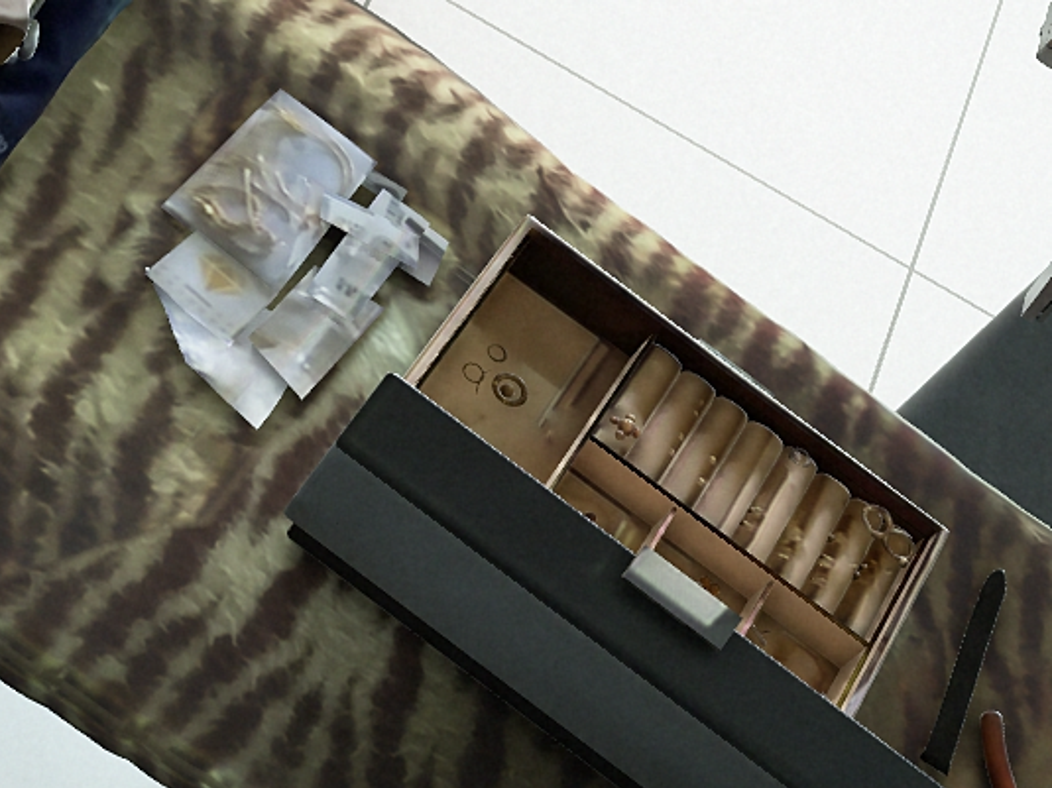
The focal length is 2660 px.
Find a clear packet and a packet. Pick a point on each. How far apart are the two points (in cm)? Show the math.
Clear packet: pixel (297, 335), depth ≈ 99.6 cm
Packet: pixel (211, 276), depth ≈ 99.6 cm
Offset across the image ≈ 3.9 cm
Depth offset = 99.6 − 99.6 = 0.0 cm
Distance = √(offset across the image² + depth offset²) = √(3.9² + 0.0²) = 3.9 cm
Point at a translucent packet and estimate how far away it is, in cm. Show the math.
Pixel: (356, 281)
Edge pixels: (328, 258), (374, 292)
Span in pixels = √((374 − 328)² + (292 − 258)²) = 57 px
Actual span ≈ 2.2 cm
Depth = focal length × actual span / span in pixels = 2660 × 2.2 / 57 = 102.7 cm
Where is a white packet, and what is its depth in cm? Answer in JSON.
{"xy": [201, 348], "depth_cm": 98.0}
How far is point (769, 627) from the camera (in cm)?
97.5
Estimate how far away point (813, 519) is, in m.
0.986
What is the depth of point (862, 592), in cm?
97.7
